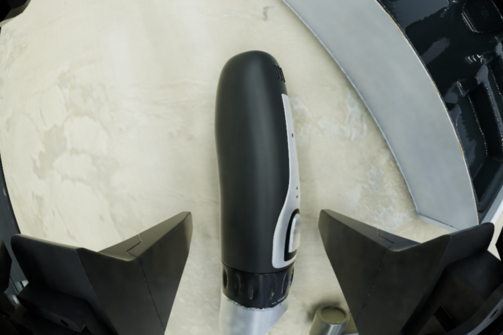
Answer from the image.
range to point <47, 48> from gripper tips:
209 millimeters.
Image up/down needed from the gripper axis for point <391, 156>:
Up.
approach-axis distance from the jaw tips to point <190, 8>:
48 millimeters.
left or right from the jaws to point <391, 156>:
Right.
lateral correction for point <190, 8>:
Left.
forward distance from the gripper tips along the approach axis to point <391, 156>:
29 millimeters.
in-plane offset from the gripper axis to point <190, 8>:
Left: 41 millimeters / up: 124 millimeters.
